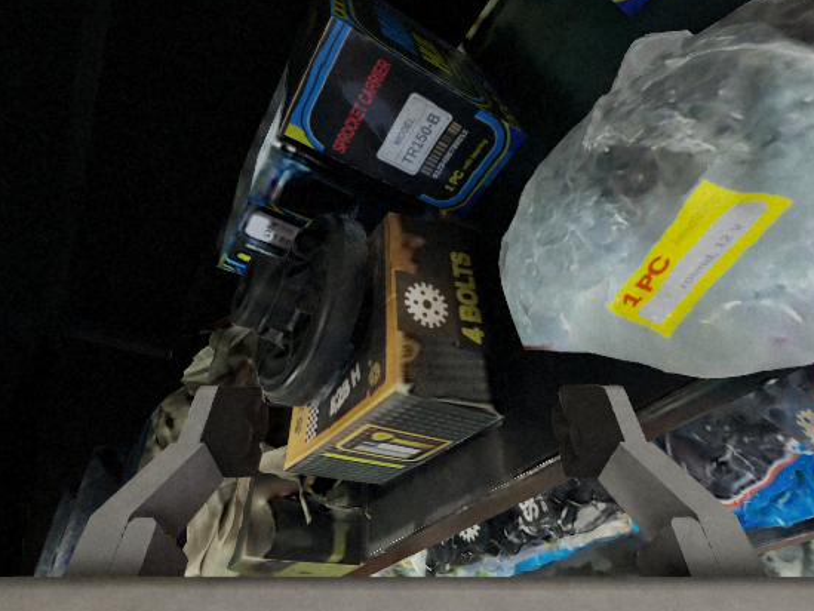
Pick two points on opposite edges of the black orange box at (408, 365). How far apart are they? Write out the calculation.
Actual span ≈ 17.4 cm
Endpoints: (391, 480), (430, 221)
Span in pixels = sqrt((430 - 391)^2 + (480 - 221)^2) = 262 px
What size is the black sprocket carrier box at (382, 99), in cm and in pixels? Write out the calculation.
Actual span ≈ 17.8 cm
Endpoints: (294, 41), (496, 174)
Span in pixels = sqrt((496 - 294)^2 + (174 - 41)^2) = 242 px
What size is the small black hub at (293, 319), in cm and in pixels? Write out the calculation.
Actual span ≈ 11.8 cm
Endpoints: (272, 401), (320, 215)
Span in pixels = sqrt((320 - 272)^2 + (401 - 215)^2) = 192 px
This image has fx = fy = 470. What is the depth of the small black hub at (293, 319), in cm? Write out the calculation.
Distance from the camera = focal length * actual span / span in pixels = 470 * 11.8 / 192 = 28.9 cm
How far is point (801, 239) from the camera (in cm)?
11.1
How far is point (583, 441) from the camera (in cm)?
10.8
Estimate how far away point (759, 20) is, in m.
0.152
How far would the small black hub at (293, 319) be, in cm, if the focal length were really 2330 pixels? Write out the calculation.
Distance from the camera = focal length * actual span / span in pixels = 2330 * 11.8 / 192 = 143.2 cm
